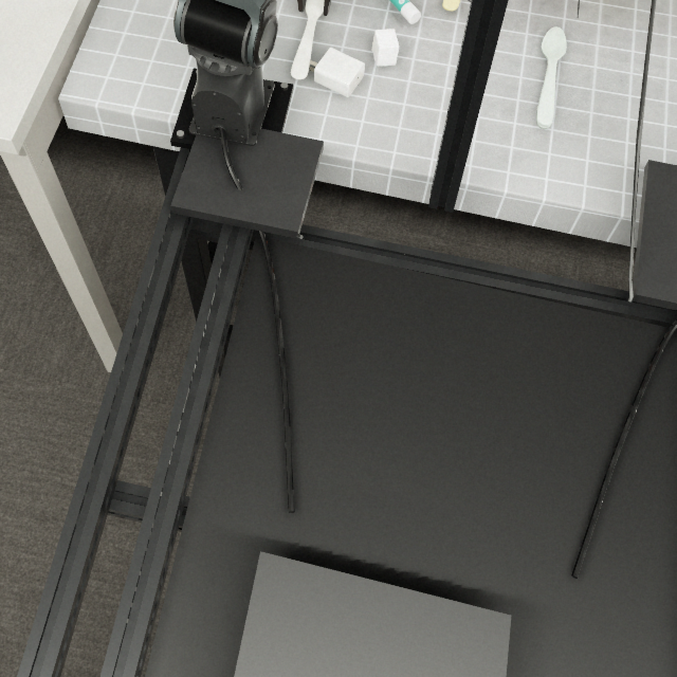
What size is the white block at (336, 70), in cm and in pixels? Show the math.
Actual size ≈ 5.8 cm
Edges: (318, 62), (359, 81)
Apparent size = √((359 - 318)² + (81 - 62)²) = 45 px
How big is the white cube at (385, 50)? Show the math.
Actual size ≈ 4.4 cm
Edges: (385, 29), (385, 65)
Apparent size = 65 - 29 = 36 px
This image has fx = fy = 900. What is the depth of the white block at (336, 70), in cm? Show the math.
Depth = focal length · actual size / apparent size = 900 · 5.8 / 45 = 116.0 cm
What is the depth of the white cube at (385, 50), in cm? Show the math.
Depth = focal length · actual size / apparent size = 900 · 4.4 / 36 = 110.0 cm
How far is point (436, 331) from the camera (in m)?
0.982
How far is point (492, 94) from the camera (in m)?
1.166
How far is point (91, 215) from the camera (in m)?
1.924
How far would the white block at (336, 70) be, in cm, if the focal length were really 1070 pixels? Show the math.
Depth = focal length · actual size / apparent size = 1070 · 5.8 / 45 = 137.9 cm
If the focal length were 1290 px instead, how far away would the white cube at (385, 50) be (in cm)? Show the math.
Depth = focal length · actual size / apparent size = 1290 · 4.4 / 36 = 157.7 cm
